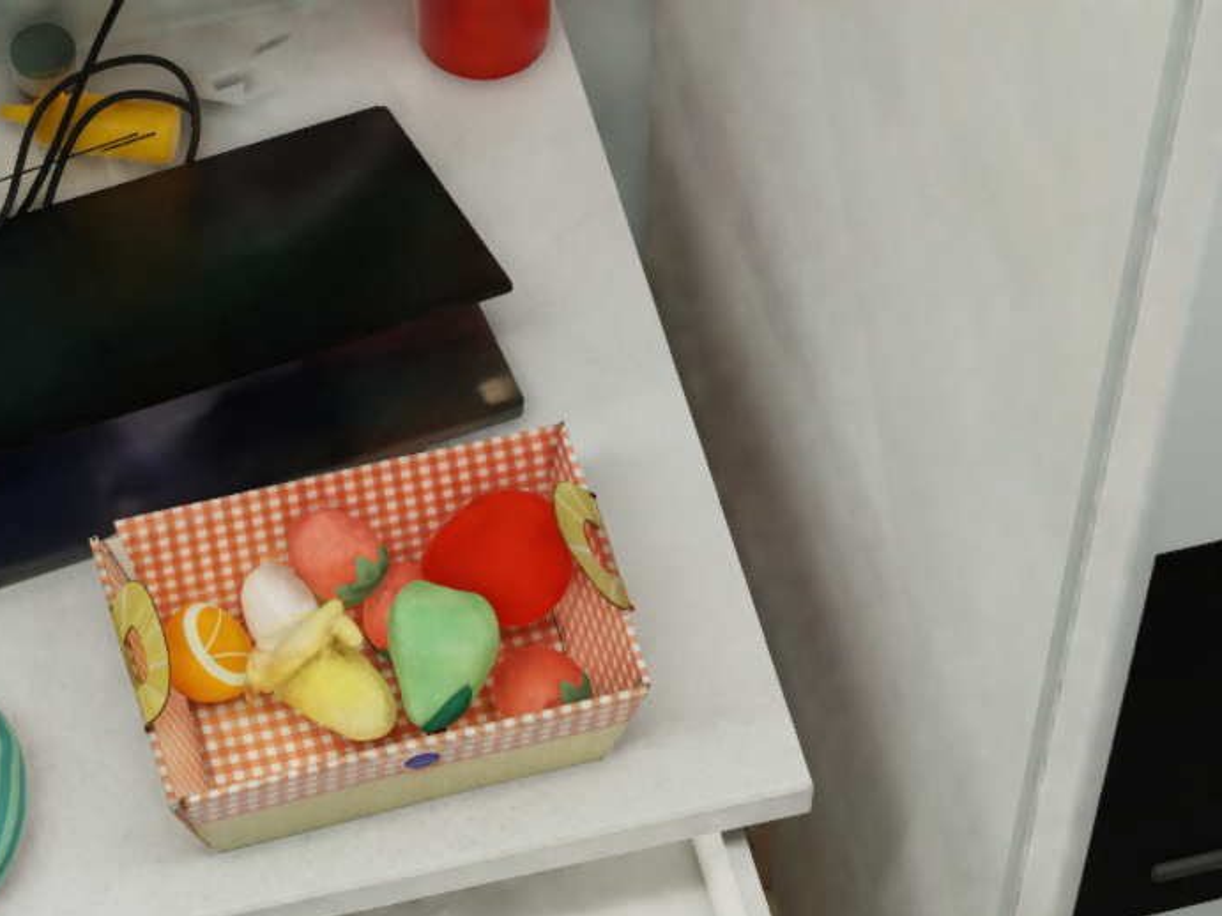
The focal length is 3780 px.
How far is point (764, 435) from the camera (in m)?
2.369
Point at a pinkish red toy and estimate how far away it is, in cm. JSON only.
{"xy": [335, 550], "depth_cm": 204.7}
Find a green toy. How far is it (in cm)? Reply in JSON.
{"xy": [439, 626], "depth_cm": 200.8}
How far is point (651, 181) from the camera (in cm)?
255.8
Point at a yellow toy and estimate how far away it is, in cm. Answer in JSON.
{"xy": [335, 679], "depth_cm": 203.8}
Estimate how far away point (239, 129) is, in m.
2.324
